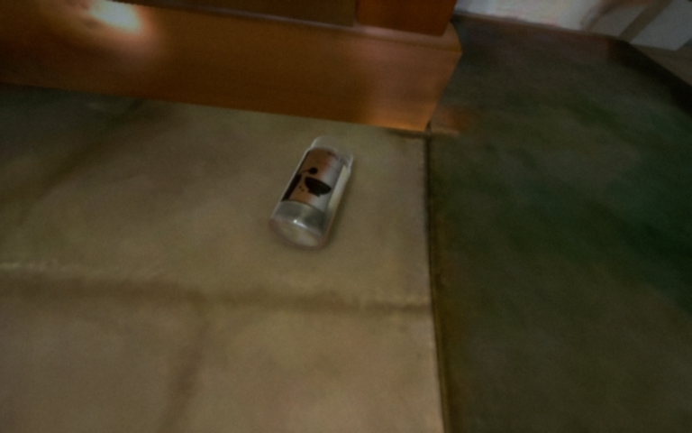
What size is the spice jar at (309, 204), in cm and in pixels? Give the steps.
True span ≈ 9.6 cm
Endpoints: (290, 244), (342, 140)
Apparent span = √((342 − 290)² + (244 − 140)²) = 116 px
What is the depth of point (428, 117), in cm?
24.5
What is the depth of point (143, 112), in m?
0.228
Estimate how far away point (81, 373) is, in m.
0.119
